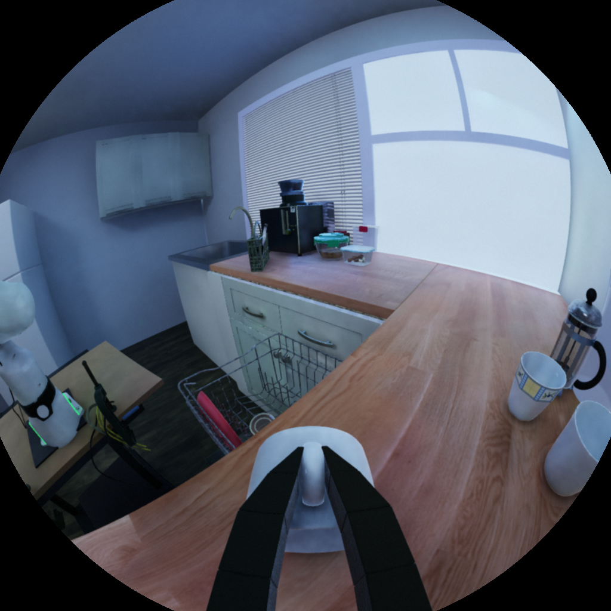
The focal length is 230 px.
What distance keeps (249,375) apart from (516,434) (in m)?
1.261

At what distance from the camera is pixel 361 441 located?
23.5 centimetres

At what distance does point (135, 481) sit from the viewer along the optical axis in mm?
606

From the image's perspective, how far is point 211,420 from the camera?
409mm

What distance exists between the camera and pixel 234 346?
1.238 m

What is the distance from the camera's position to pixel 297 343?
821 millimetres

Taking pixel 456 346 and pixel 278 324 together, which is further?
pixel 278 324

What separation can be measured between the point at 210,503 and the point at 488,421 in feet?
1.172

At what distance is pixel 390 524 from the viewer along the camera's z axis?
0.050 m

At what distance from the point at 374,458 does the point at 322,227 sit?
3.868 ft

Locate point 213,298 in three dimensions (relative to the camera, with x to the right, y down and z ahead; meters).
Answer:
(-0.516, -0.038, 1.214)

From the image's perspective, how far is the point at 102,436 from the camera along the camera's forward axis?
0.332 m

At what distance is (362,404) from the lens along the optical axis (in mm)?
290

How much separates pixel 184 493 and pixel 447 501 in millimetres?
279

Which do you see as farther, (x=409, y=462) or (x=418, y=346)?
(x=418, y=346)

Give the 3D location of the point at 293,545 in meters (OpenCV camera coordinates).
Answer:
(-0.009, 0.190, 0.110)

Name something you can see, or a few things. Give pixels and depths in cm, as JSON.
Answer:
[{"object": "food container", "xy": [357, 257], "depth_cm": 91.5}, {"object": "small white cup", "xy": [539, 375], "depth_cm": 20.4}, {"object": "cutlery basket", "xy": [249, 244], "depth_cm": 91.8}, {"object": "french press", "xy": [561, 347], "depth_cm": 20.0}]
